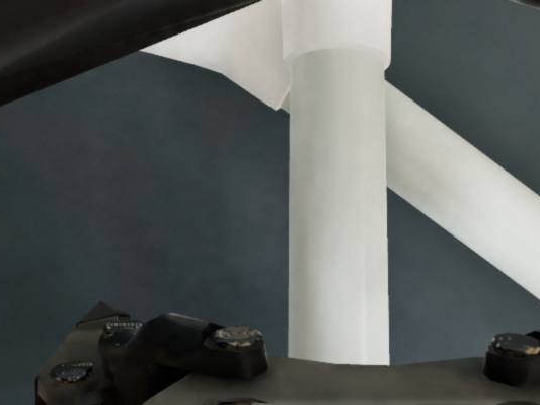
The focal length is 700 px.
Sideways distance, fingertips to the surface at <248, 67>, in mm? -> About 28 mm to the left.
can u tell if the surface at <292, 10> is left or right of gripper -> From what I can see, left.
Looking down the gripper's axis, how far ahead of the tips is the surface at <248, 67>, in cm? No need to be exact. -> Still 3 cm.
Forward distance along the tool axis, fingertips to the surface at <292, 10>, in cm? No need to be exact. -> Close to 1 cm.
